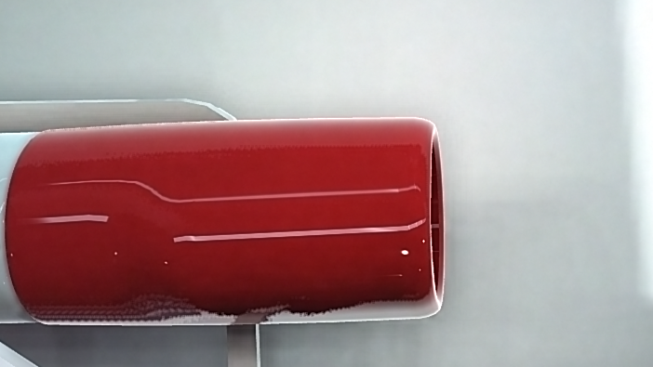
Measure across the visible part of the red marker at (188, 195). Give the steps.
True size ≈ 1.5 cm
Opposite edges: (186, 121), (192, 325)
Apparent size = √((192 − 186)² + (325 − 121)²) = 204 px
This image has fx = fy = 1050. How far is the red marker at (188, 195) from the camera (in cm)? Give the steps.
Depth = focal length × true size / apparent size = 1050 × 1.5 / 204 = 7.7 cm
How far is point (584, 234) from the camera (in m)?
0.11
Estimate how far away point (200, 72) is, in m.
0.11
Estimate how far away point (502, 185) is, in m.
0.11
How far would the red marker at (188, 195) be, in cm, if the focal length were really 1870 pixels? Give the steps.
Depth = focal length × true size / apparent size = 1870 × 1.5 / 204 = 13.8 cm
